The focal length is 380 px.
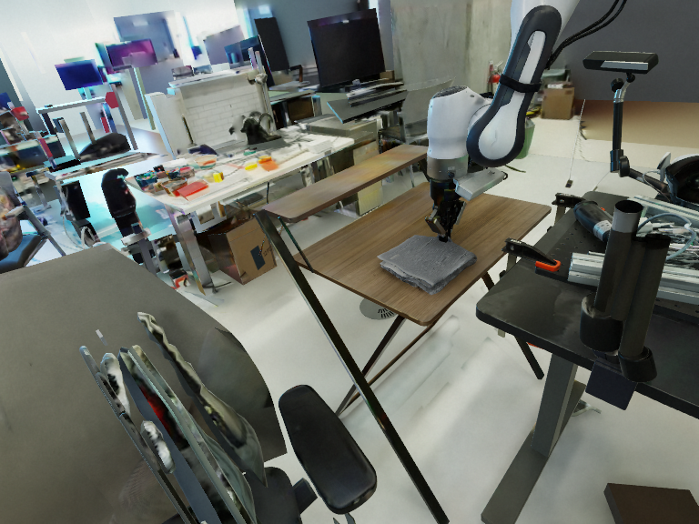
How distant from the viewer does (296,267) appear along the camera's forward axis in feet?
3.324

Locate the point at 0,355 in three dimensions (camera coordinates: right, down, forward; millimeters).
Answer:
(-534, 143, 579)

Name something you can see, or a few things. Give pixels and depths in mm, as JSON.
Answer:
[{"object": "black cylinder", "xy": [597, 225], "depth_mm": 740}, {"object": "gray cloth", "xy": [424, 262], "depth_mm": 887}]

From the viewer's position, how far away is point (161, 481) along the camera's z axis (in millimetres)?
464

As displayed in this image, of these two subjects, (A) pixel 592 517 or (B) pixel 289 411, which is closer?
(B) pixel 289 411

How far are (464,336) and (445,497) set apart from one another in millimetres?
698

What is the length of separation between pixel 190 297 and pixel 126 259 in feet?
5.581

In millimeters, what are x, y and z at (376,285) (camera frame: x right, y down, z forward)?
(62, 54, 880)

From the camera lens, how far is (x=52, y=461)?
0.635 meters

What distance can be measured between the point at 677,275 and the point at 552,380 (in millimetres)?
452

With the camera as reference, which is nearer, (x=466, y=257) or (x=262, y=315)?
(x=466, y=257)

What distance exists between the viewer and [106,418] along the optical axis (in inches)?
26.31

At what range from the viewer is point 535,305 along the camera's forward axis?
651mm

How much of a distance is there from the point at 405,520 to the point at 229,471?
74.5cm

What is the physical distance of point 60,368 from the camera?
623mm

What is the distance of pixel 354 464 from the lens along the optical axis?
1.931 feet

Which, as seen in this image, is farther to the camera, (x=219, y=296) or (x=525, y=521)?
(x=219, y=296)

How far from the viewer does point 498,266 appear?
209.2 cm
